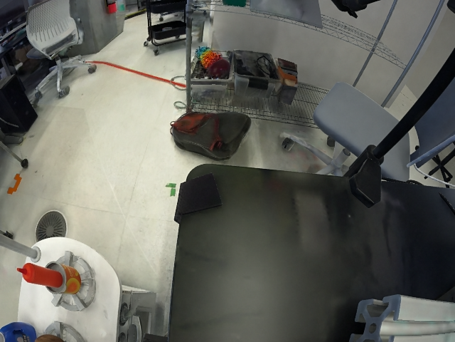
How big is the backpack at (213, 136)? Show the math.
Real size ≈ 37.3 cm
Edge pixels: (173, 137), (245, 136)
Apparent size = sqrt((245 - 173)^2 + (137 - 136)^2) = 72 px
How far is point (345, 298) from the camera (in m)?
0.109
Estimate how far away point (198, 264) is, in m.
0.118
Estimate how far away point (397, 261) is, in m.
0.125
